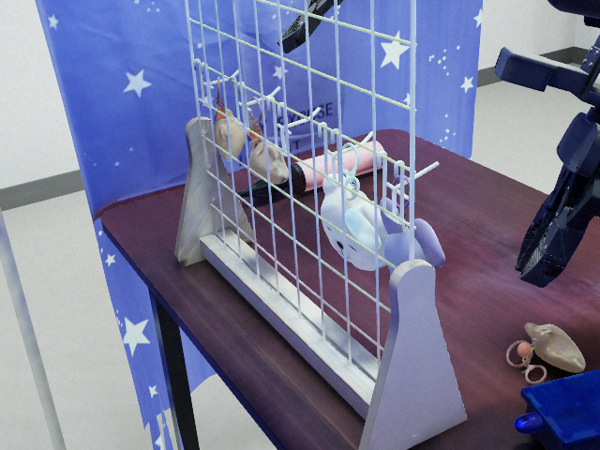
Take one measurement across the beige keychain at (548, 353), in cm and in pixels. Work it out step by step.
True span ≈ 6.5 cm
Edges: (525, 378), (566, 334)
Span in the image = √((566 - 525)² + (378 - 334)²) = 60 px
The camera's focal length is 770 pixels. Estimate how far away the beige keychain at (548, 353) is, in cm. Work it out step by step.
Depth = focal length · true span / span in the image = 770 · 6.5 / 60 = 83.4 cm
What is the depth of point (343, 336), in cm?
82.9
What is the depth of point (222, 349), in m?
0.875
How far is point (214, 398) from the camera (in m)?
1.940
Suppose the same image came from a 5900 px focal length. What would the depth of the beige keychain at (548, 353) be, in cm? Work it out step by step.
Depth = focal length · true span / span in the image = 5900 · 6.5 / 60 = 639.2 cm
